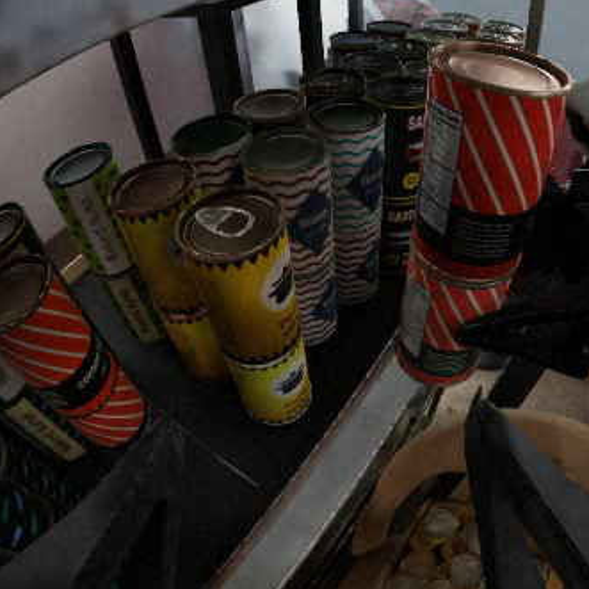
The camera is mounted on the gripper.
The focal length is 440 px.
**Question:** Which one is closer up, the red orange corned beef can near <36, 312> or the spot at pixel <207, 322>?
**Answer:** The red orange corned beef can near <36, 312>

**Question:** Quick one: the spot at pixel <242, 2> nearer the lens than the spot at pixel <347, 248>? Write 1 for yes and 0 for no.
**Answer:** 0

**Question:** what's the real distance the red orange corned beef can near <36, 312> to the spot at pixel <347, 248>
Round it. Write numbers in words.
**Answer:** Twenty-three centimetres

**Question:** Which has more distance from the camera: the spot at pixel <404, 191> or the spot at pixel <184, 282>?
**Answer:** The spot at pixel <404, 191>

**Question:** Can you tell how far the spot at pixel <461, 194> is from the camera? Round it. Write numbers in words.
**Answer:** Fifteen centimetres

**Question:** Tell me the distance from the camera to the spot at pixel <463, 461>. Round it. Write numbers in words.
**Answer:** Fifty-one centimetres

**Question:** Give an estimate of the distance between the spot at pixel <463, 461> and the spot at pixel <207, 322>. Round it. Write numbers in words.
**Answer:** Forty-one centimetres

